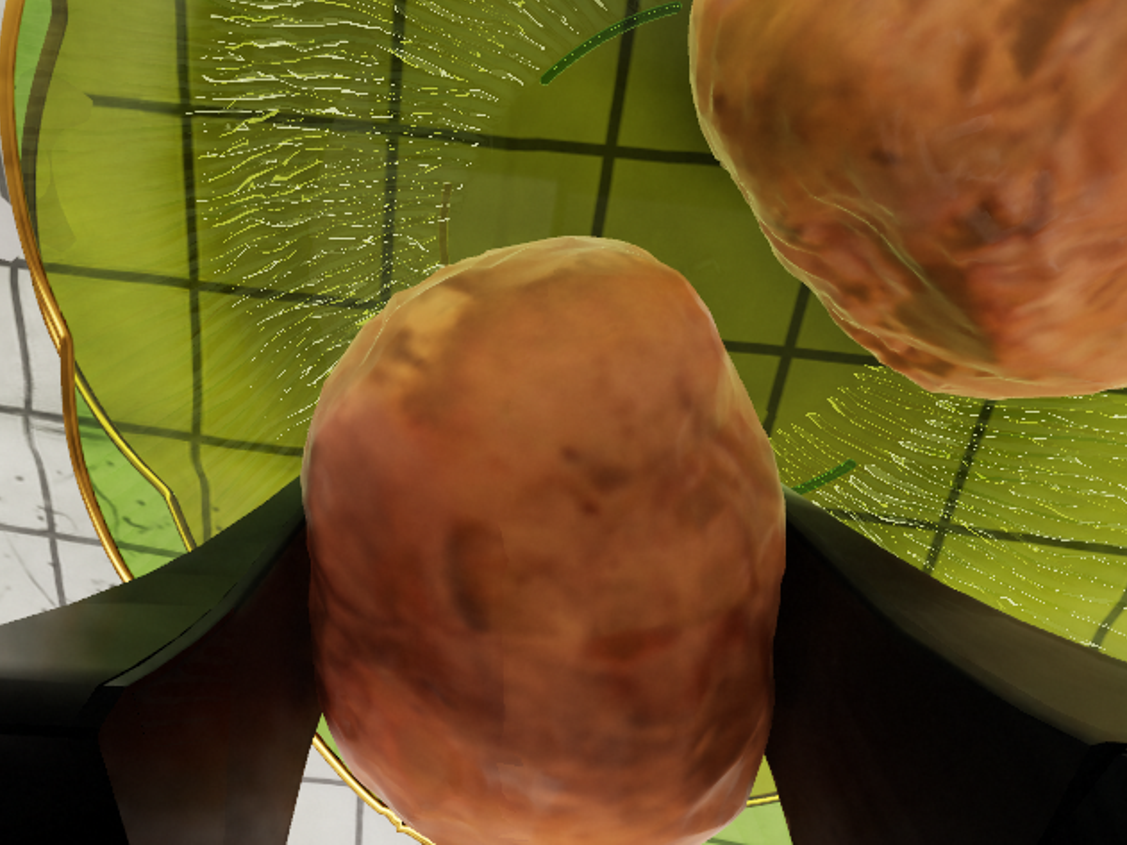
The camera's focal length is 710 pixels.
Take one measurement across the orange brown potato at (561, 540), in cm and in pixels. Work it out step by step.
Actual size ~ 5.2 cm
Endpoints: (307, 540), (785, 540)
Apparent size = 785 - 307 = 478 px
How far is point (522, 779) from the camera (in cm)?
7.4
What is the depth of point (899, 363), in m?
0.12
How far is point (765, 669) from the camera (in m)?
0.08
